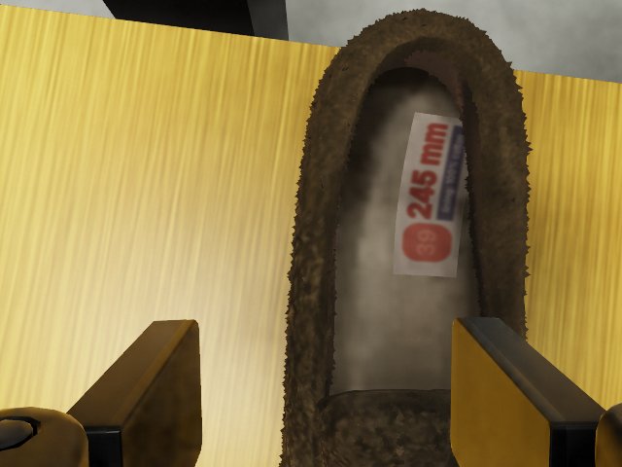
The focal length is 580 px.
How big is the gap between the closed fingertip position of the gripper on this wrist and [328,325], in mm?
86

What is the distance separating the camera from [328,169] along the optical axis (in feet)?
0.578

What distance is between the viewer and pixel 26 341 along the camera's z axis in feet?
0.807

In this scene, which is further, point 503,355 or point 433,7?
point 433,7

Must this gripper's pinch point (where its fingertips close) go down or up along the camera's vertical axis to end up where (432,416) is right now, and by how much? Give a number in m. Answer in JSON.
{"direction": "down", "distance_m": 0.024}

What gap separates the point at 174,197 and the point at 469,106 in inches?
5.08

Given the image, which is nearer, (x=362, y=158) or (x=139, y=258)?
(x=362, y=158)

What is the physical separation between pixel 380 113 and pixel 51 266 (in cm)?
15.2

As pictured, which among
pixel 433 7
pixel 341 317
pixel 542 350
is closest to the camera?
pixel 341 317

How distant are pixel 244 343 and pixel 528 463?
19.3cm

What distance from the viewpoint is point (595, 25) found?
1030 millimetres

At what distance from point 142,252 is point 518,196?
0.506ft

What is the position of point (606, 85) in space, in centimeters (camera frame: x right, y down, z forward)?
(13.0, -6.5, 25.7)

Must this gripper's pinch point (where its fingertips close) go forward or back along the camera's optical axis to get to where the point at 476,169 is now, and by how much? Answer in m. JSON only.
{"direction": "forward", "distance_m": 0.096}

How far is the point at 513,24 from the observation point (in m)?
1.030

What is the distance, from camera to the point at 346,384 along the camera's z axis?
21.6 cm

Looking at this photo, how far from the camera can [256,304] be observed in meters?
0.247

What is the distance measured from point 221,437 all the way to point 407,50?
16.8 centimetres

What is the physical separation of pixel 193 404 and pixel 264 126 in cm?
18.2

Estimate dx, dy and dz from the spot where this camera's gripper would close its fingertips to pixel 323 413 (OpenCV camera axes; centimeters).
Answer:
(0.1, 2.8, 7.1)

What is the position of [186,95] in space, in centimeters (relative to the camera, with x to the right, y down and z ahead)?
(-5.5, -6.0, 25.7)

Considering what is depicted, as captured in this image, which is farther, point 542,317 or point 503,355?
point 542,317

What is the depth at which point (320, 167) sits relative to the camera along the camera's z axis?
178mm

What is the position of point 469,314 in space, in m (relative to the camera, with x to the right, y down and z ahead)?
(0.058, 0.029, 0.212)

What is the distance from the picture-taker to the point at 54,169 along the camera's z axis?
0.253m

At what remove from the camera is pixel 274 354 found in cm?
24.5

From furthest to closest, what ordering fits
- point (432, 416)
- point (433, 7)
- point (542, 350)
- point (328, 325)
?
point (433, 7) > point (542, 350) > point (328, 325) > point (432, 416)
